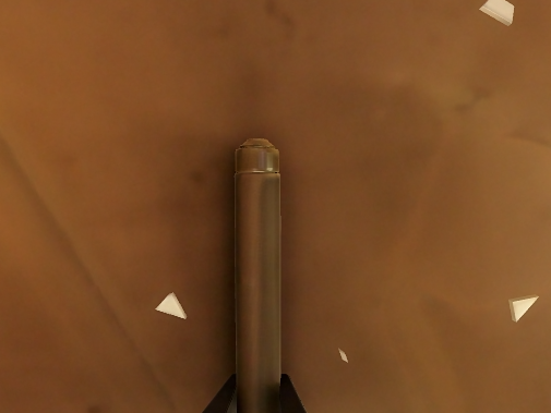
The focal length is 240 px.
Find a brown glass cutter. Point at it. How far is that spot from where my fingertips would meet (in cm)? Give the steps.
Where the fingertips would meet: at (260, 388), depth: about 8.5 cm
Brown glass cutter: at (264, 412), depth: about 7.1 cm
Ahead = object depth - fingertip depth = 7.1 - 8.5 = -1.4 cm
Right of the fingertips: about 0.2 cm
Down from the fingertips: about -0.5 cm
Total distance = sqrt(ahead^2 + right^2 + down^2) = sqrt((-1.4)^2 + 0.2^2 + (-0.5)^2) = 1.5 cm
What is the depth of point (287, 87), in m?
0.079
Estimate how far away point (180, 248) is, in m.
0.083
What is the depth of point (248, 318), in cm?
6.9
